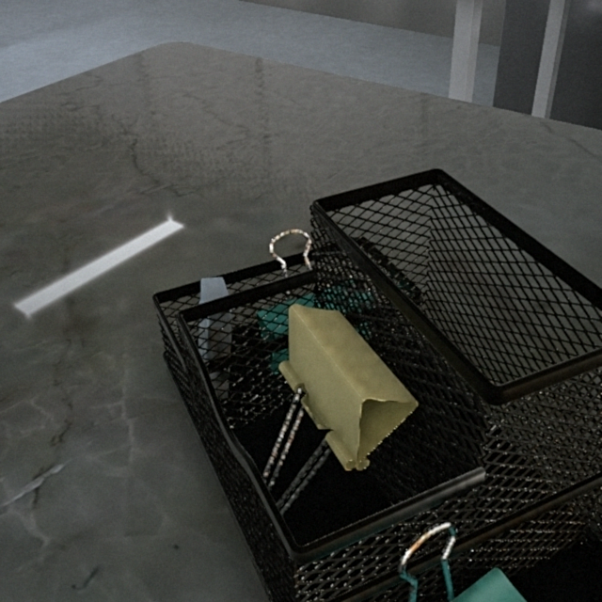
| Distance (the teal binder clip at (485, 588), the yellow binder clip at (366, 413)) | 0.058 m |
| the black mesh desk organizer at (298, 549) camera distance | 0.157 m |
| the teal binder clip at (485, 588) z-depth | 0.188 m |
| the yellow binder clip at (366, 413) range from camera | 0.205 m |
